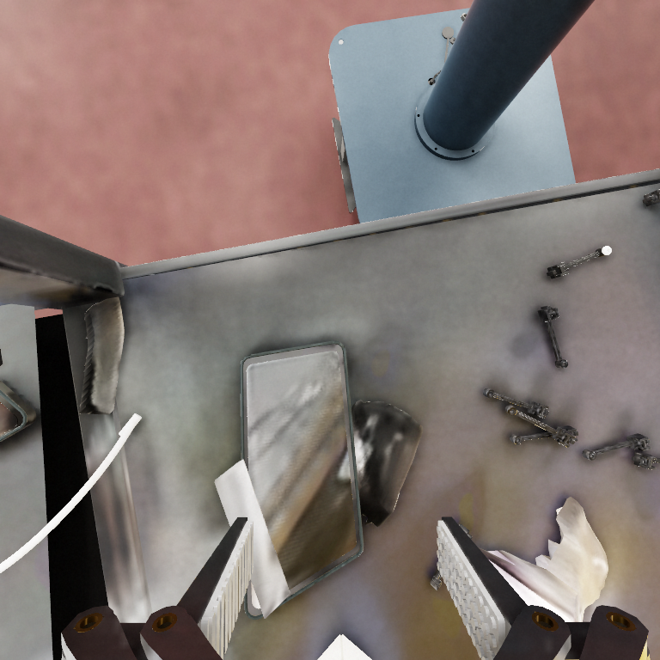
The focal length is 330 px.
- Which way should you move, and how far in each direction, so you point directly at the clip @ (x=559, y=435)? Report lengths in inches. Reply in plain English.
- You'd go 6.5 in to the right and 0.8 in up.
- So is the slender black rod @ (x=555, y=270) left of the fingers, or right of them? Reply in plain English.
- Looks like right.
- lateral/vertical alignment correction for the thin flat strip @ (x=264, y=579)
Report lengths in inches. Reply in plain English.
- I'd say 2.1 in to the left and 3.1 in down.
- What is the forward (approach-axis) distance from the jaw tips to the clip @ (x=559, y=435)? Report lengths in inches. Reply in plain English.
- 3.4 in more.
